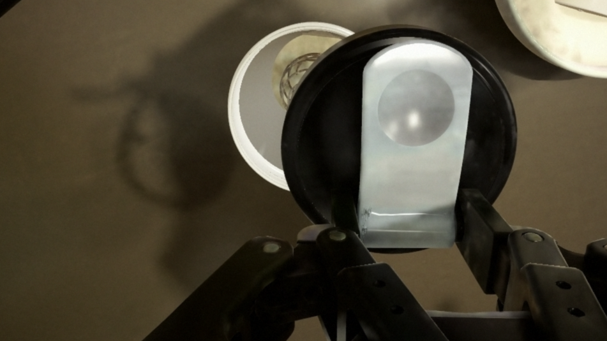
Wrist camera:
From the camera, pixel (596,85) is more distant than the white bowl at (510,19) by 0.07 meters.
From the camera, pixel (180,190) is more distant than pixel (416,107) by 0.25 meters.
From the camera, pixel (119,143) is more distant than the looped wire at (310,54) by 0.07 meters.
